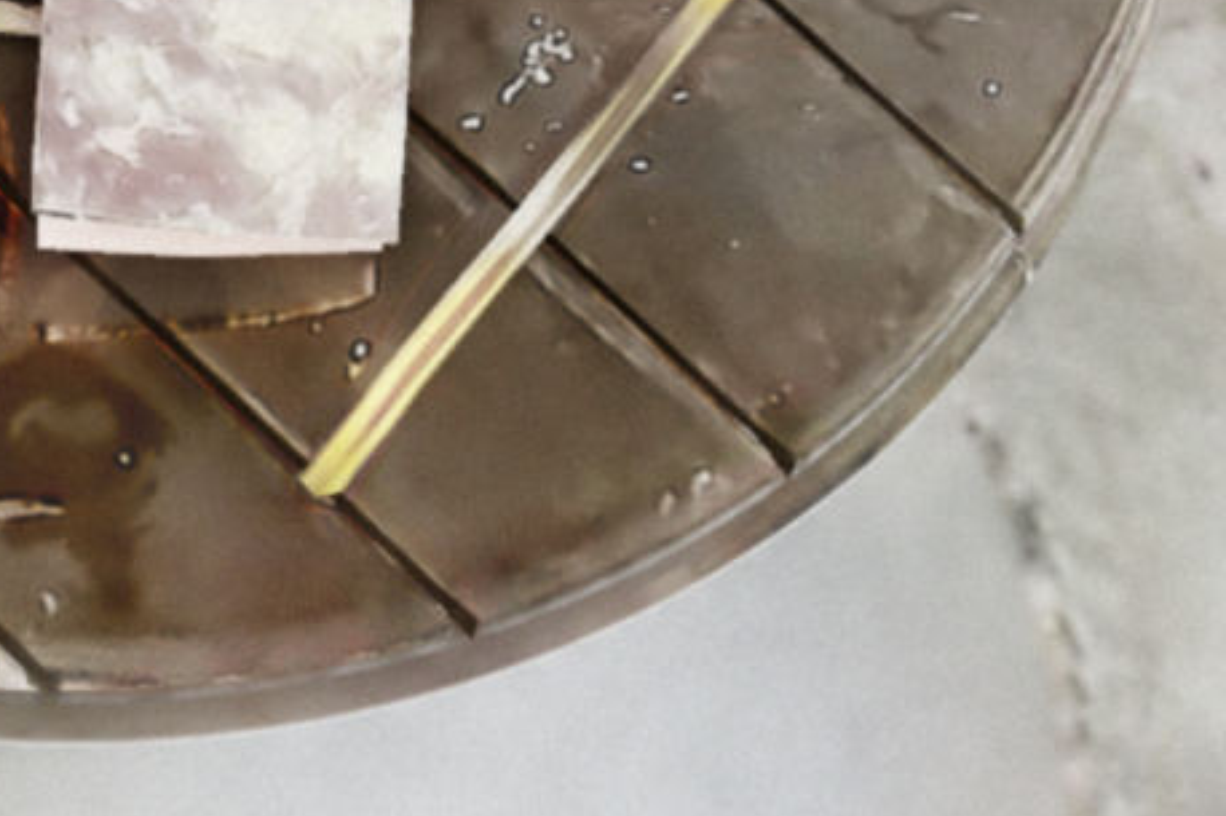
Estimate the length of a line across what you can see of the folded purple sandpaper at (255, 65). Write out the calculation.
Physical span: about 11.2 cm
Edges: (40, 55), (406, 73)
Apparent span = sqrt((406 - 40)^2 + (73 - 55)^2) = 366 px
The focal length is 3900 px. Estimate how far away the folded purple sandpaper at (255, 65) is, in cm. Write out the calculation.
Distance = focal length * physical span / apparent span = 3900 * 11.2 / 366 = 119.3 cm
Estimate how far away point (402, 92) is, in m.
1.178
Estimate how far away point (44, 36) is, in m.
1.160
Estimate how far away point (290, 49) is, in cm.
117.5
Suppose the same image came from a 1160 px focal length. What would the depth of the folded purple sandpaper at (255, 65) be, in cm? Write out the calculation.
Distance = focal length * physical span / apparent span = 1160 * 11.2 / 366 = 35.5 cm
